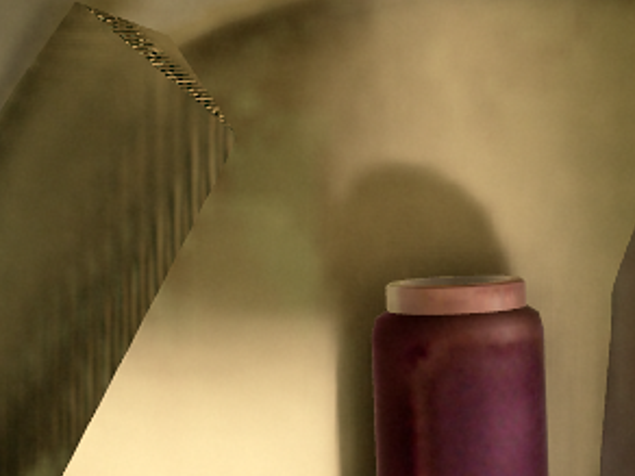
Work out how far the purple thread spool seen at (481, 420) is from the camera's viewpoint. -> Approximately 13.4 centimeters.
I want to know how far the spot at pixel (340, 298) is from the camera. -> The camera is 15.5 centimeters from the spot at pixel (340, 298).
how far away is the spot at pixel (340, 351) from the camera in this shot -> Depth: 15.6 centimeters.
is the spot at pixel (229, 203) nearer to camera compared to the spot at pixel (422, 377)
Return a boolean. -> False
